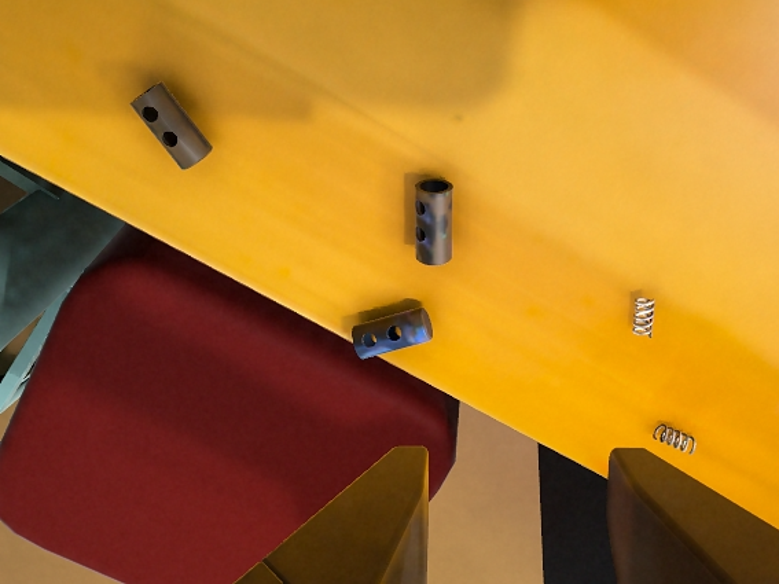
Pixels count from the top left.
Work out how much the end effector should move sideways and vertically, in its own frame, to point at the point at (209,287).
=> 13.8 cm to the left and 8.4 cm down
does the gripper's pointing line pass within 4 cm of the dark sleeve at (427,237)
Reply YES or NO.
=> YES
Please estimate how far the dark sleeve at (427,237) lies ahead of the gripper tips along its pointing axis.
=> approx. 9.2 cm
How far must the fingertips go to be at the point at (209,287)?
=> approx. 37.9 cm
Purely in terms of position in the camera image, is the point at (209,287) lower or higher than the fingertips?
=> higher
